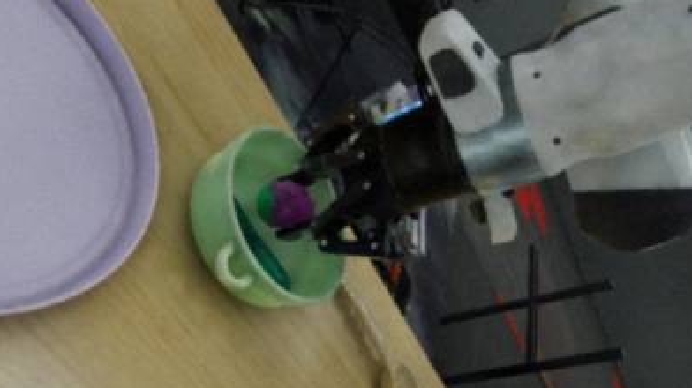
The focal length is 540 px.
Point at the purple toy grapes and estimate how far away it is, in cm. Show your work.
Location: (278, 208)
Edge pixels: (255, 203), (315, 203)
Size in the image = 315 - 255 = 60 px
True size ≈ 5.2 cm
Distance from the camera = focal length * true size / size in the image = 540 * 5.2 / 60 = 46.8 cm
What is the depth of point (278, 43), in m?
0.737
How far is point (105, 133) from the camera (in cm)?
36.9
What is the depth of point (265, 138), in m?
0.464
